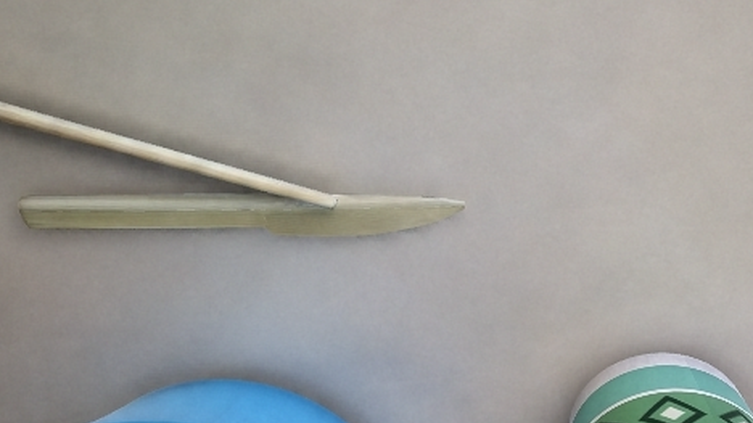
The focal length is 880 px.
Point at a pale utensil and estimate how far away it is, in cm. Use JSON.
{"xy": [71, 209], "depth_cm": 28.7}
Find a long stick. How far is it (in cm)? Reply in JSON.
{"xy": [84, 134], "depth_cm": 27.3}
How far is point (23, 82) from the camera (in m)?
0.275
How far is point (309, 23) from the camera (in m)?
0.263
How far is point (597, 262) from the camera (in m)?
0.288
